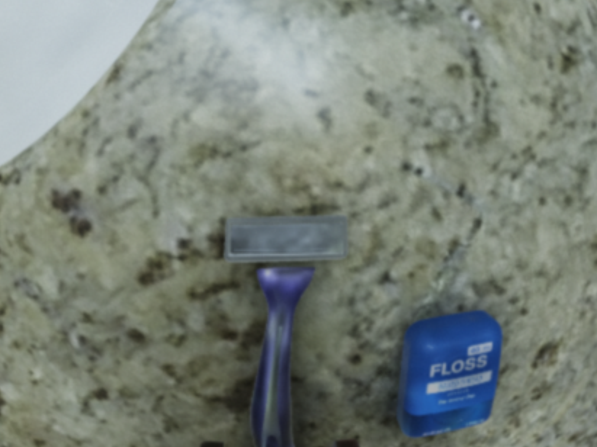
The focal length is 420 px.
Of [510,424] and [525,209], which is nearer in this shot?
[525,209]

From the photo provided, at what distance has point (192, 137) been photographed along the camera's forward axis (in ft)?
0.452

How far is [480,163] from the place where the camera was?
14.9cm

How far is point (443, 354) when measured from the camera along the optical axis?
0.144 metres

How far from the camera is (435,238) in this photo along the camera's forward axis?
153 millimetres

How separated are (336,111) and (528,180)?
0.084 m

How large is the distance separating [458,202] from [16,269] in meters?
0.175

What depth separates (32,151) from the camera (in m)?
0.134

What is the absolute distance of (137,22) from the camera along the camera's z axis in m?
0.233

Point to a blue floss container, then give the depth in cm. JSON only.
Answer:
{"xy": [453, 357], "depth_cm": 14.5}

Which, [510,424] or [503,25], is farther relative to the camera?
[510,424]

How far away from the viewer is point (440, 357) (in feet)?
0.474

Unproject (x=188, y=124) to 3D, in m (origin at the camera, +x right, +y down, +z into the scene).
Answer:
(-0.037, -0.034, 0.137)

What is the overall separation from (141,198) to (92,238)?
26 mm

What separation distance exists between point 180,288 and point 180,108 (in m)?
0.065

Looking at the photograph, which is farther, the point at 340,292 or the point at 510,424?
the point at 510,424

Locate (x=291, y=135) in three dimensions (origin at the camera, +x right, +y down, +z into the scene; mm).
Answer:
(-2, -30, 141)

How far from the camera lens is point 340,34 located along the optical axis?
0.135 metres

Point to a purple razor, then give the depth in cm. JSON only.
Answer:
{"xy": [275, 373], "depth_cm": 13.2}
